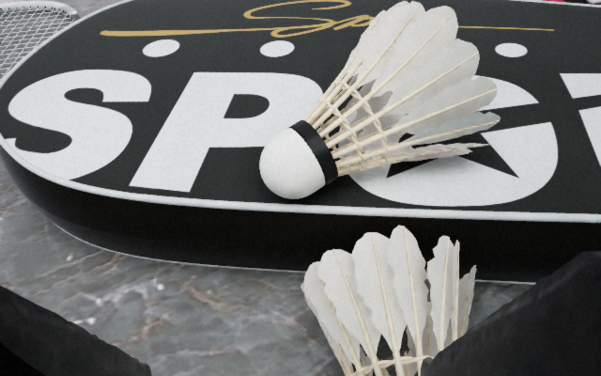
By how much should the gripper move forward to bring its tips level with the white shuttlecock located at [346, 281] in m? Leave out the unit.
0.07
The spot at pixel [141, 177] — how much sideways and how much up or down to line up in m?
left by 0.07 / up by 0.01
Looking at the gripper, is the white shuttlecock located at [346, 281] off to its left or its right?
right
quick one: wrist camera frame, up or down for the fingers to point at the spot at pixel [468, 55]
up
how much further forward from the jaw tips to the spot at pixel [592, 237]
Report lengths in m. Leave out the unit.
0.09
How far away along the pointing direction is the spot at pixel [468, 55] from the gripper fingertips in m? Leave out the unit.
0.09
